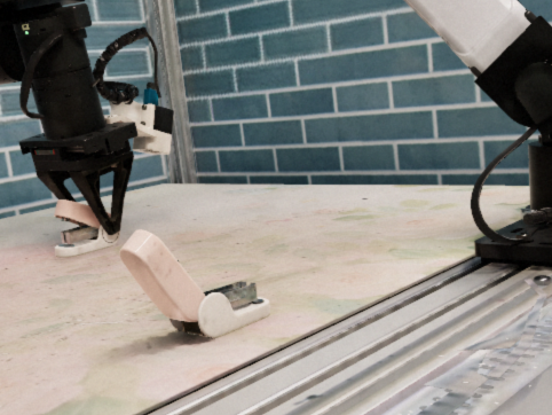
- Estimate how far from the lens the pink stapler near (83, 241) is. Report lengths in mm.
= 778
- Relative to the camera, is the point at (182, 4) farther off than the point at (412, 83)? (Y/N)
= Y
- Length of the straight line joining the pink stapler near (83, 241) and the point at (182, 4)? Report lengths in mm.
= 625
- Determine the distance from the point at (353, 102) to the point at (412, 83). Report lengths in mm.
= 97
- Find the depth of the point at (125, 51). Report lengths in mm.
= 1279
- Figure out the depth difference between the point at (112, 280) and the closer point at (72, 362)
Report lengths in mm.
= 195
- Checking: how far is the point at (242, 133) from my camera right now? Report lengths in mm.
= 1263
